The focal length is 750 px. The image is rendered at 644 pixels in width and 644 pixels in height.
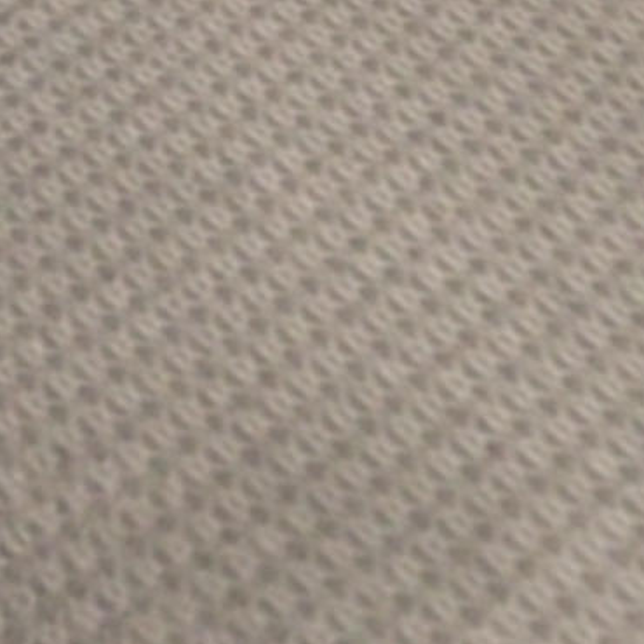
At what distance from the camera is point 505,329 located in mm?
174

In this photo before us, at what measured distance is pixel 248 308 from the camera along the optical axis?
0.599 feet

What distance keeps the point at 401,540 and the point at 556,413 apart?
1.79 inches

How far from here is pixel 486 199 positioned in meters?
0.183

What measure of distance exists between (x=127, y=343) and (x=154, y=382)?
12 millimetres

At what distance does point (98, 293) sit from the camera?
0.616 ft

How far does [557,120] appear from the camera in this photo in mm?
186

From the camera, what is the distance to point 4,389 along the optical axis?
0.184m

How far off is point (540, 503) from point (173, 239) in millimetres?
108

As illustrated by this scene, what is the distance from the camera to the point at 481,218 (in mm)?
182

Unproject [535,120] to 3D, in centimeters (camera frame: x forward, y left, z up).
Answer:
(18.7, -5.5, 5.1)

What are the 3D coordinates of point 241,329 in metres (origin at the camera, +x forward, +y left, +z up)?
(0.182, 0.019, -0.002)

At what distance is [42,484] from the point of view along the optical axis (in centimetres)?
17.7

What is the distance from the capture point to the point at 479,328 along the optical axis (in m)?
0.175

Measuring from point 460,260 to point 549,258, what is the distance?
2.2cm

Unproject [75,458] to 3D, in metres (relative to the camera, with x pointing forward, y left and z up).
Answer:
(0.178, 0.056, -0.031)

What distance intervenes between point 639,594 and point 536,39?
0.139 m

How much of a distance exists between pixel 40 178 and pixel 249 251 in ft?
0.190
